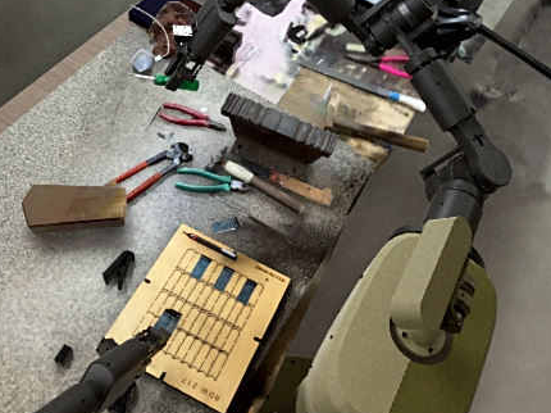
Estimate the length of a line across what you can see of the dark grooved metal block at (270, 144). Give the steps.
Actual span ≈ 13.4 cm
Edge pixels: (262, 165), (284, 112)
Span in the image = √((284 − 262)² + (165 − 112)²) = 57 px
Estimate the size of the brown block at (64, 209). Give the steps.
Actual span ≈ 18.8 cm
Edge pixels: (23, 209), (126, 209)
Span in the image = 126 − 23 = 103 px
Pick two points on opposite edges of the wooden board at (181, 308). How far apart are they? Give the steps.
Actual span ≈ 25.0 cm
Edge pixels: (139, 286), (256, 347)
Span in the image = √((256 − 139)² + (347 − 286)²) = 132 px
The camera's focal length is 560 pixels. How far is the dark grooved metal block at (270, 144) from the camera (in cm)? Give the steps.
Depth = focal length × actual span ÷ span in the image = 560 × 13.4 ÷ 57 = 131.6 cm
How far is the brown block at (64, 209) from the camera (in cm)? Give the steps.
Depth = focal length × actual span ÷ span in the image = 560 × 18.8 ÷ 103 = 102.2 cm
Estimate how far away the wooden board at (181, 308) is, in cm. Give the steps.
Depth = focal length × actual span ÷ span in the image = 560 × 25.0 ÷ 132 = 106.1 cm
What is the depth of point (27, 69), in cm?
196.0
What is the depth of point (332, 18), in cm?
103.6
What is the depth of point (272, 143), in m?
1.28
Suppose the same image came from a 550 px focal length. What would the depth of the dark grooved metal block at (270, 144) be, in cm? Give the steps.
Depth = focal length × actual span ÷ span in the image = 550 × 13.4 ÷ 57 = 129.3 cm
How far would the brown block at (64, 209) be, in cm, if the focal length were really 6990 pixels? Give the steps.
Depth = focal length × actual span ÷ span in the image = 6990 × 18.8 ÷ 103 = 1275.8 cm
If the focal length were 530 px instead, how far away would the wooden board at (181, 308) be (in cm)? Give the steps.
Depth = focal length × actual span ÷ span in the image = 530 × 25.0 ÷ 132 = 100.4 cm
